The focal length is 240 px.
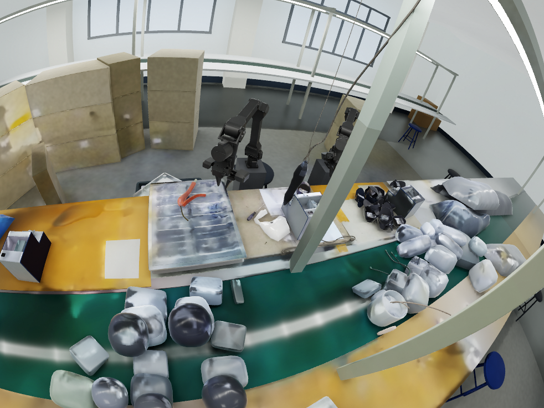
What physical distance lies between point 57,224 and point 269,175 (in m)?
1.42

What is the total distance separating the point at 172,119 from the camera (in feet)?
7.40

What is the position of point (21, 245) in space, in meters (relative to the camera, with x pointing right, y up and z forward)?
(-0.897, -0.153, 0.513)

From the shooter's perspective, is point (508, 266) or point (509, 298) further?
point (508, 266)

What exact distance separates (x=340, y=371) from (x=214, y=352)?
0.40 metres

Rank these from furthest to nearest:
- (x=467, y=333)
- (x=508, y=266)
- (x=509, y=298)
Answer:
(x=508, y=266), (x=467, y=333), (x=509, y=298)

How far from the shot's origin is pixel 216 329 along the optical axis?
2.056 feet

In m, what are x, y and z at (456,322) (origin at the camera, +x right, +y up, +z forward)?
(0.320, -0.206, 0.294)

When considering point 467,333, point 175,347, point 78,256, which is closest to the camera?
point 467,333

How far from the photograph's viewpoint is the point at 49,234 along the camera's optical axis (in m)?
0.70

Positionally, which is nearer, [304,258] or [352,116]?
[304,258]

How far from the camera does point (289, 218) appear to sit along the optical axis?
3.425 ft

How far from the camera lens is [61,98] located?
1.42m

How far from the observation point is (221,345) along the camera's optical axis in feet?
1.96

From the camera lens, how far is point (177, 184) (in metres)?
1.00

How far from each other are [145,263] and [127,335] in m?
0.34

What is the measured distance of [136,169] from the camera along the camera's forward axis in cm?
216.7

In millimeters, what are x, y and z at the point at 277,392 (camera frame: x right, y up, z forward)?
(18, -564, 561)

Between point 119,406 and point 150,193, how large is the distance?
803 millimetres

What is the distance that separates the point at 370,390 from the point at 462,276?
926mm

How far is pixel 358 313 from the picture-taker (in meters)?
0.81

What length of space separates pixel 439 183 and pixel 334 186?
1745 millimetres

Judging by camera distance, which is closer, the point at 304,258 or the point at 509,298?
the point at 509,298
